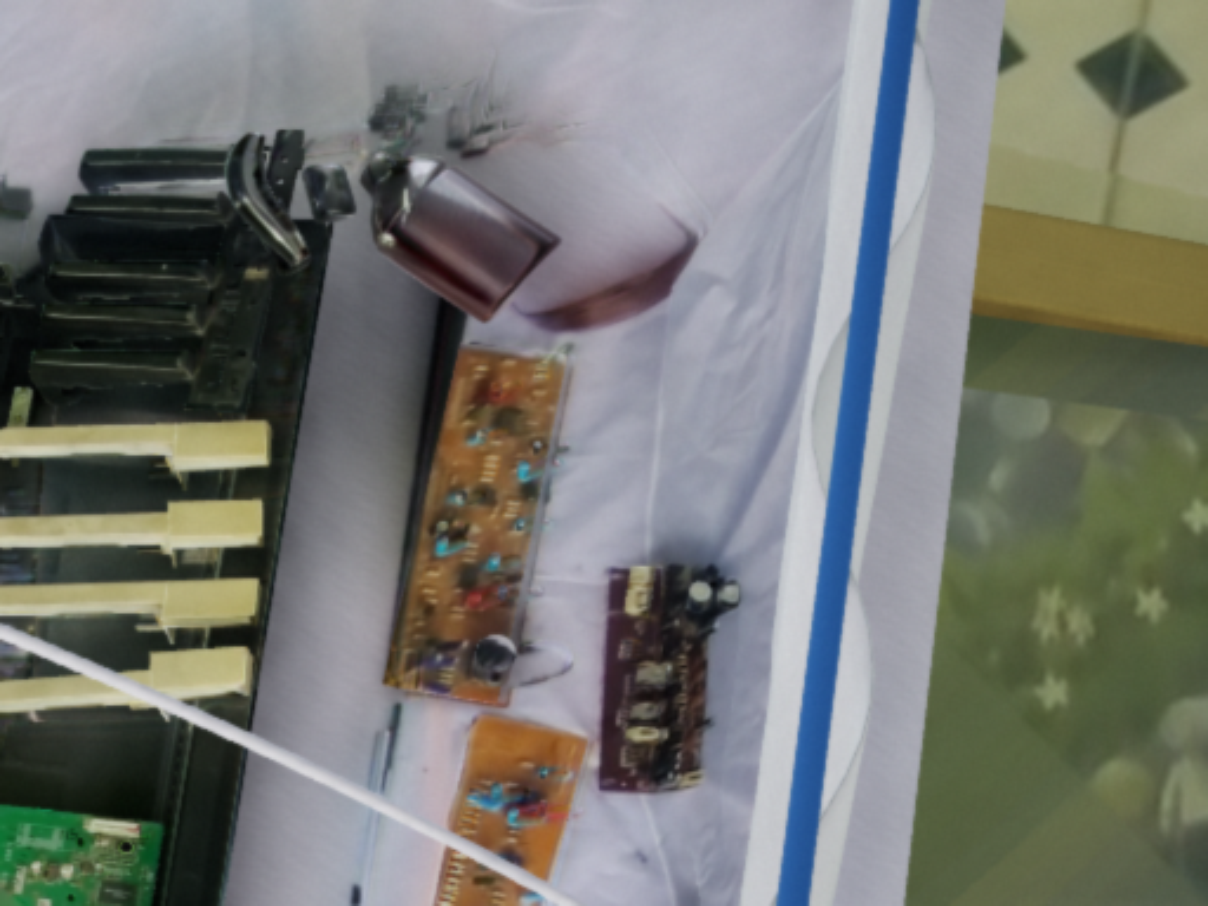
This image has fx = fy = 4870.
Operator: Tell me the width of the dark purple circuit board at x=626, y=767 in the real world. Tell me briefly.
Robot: About 0.1 feet across.
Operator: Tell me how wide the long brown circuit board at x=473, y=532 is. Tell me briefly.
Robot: Around 0.2 feet across.
